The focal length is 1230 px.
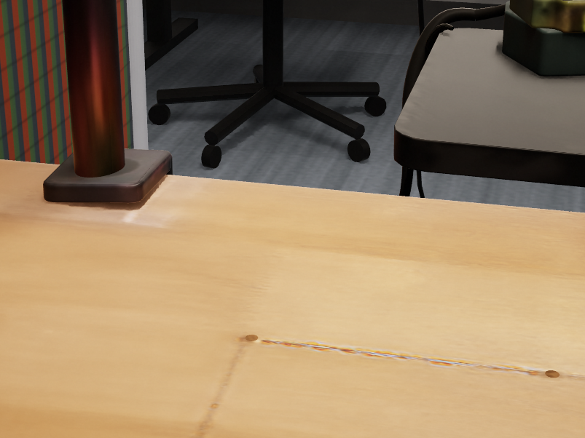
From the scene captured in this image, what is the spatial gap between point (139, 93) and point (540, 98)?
103.6 centimetres

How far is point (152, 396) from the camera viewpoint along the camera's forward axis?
15.28 inches

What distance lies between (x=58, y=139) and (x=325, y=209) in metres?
0.969

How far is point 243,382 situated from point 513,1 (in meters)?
0.474

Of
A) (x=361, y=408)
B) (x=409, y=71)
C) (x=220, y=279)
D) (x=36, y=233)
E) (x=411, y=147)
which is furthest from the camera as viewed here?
(x=409, y=71)

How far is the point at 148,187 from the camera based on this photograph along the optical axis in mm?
535

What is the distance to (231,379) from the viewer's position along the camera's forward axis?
39.8 centimetres

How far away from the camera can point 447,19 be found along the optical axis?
893mm

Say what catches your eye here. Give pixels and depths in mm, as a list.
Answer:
- stop button (543,13): 761 mm

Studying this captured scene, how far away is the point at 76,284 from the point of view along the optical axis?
18.15 inches

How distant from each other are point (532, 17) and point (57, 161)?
0.812m

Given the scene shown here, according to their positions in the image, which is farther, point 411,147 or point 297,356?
point 411,147

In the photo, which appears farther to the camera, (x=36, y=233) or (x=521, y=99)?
(x=521, y=99)

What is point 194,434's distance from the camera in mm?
369

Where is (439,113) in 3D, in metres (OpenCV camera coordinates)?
(0.084, -0.060, 0.702)

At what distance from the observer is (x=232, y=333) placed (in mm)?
427

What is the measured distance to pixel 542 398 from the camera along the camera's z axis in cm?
38.9

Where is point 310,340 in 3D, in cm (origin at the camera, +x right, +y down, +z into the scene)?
(0.6, 4.2, 42.3)
